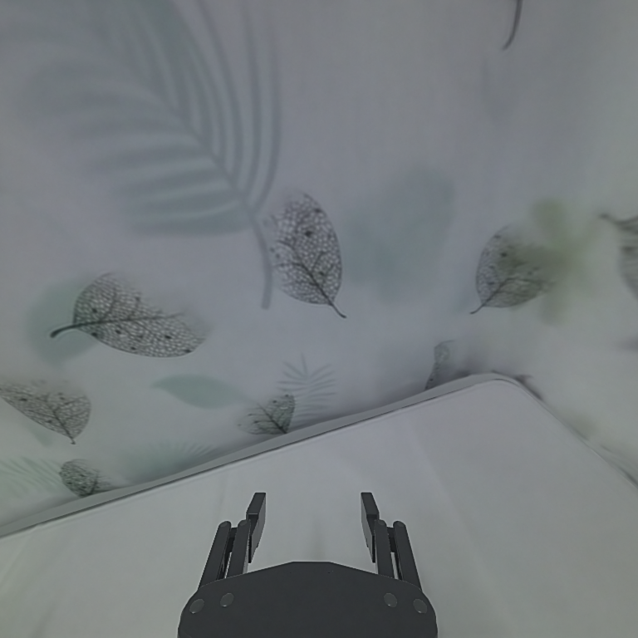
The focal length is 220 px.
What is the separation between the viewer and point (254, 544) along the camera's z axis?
0.123 m

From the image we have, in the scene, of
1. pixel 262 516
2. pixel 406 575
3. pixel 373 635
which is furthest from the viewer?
pixel 262 516

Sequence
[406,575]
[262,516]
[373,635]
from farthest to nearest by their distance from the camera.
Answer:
[262,516] → [406,575] → [373,635]

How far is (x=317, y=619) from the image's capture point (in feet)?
0.252

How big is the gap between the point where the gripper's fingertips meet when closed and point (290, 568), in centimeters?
5.7

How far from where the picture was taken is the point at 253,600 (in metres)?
0.083

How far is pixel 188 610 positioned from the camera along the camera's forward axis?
3.13 inches

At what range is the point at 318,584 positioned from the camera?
0.088 m

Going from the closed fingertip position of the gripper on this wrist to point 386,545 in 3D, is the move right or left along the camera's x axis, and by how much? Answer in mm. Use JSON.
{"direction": "right", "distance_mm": 37}

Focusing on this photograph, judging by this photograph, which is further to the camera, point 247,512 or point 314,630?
point 247,512

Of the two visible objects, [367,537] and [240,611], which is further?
[367,537]

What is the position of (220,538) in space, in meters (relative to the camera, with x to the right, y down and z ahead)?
(-0.050, 0.112, 0.114)

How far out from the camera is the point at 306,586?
0.087 metres

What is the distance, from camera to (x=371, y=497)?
0.144 meters

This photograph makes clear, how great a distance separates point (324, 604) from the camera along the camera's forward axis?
8.1 cm

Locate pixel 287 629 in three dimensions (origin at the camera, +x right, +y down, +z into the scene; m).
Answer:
(-0.011, 0.102, 0.074)

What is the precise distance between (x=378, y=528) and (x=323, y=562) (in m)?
0.040

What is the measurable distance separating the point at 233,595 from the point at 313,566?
0.103ft

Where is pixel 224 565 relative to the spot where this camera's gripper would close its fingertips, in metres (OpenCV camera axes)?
(-0.044, 0.001, -0.033)

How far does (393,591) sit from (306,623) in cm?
3.4

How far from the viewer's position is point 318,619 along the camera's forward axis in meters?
0.077

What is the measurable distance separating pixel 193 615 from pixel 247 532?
0.138 feet

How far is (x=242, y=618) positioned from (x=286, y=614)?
0.048ft

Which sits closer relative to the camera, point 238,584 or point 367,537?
point 238,584

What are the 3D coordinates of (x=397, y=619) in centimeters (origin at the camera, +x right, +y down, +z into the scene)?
(2.7, 10.3, 7.7)

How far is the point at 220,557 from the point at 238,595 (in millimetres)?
26
